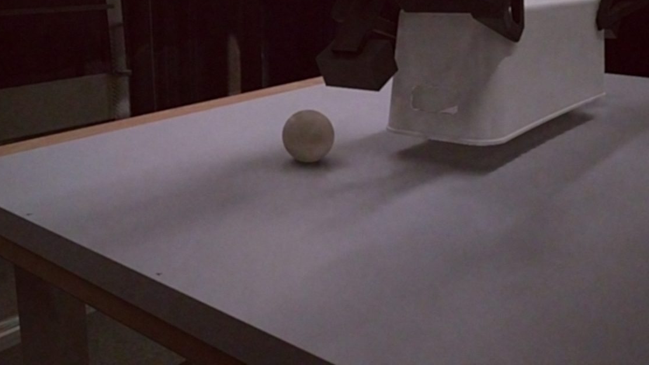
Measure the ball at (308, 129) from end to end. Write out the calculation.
True size ≈ 3.9 cm
Endpoints: (308, 109), (308, 161)
Apparent size = 161 − 109 = 52 px
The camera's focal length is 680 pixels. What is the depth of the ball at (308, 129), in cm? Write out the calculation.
Distance = focal length × true size ÷ apparent size = 680 × 3.9 ÷ 52 = 51.0 cm
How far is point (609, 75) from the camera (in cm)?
91.7
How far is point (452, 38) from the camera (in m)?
0.487
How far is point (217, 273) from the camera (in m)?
0.338
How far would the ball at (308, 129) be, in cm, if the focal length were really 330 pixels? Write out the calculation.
Distance = focal length × true size ÷ apparent size = 330 × 3.9 ÷ 52 = 24.8 cm
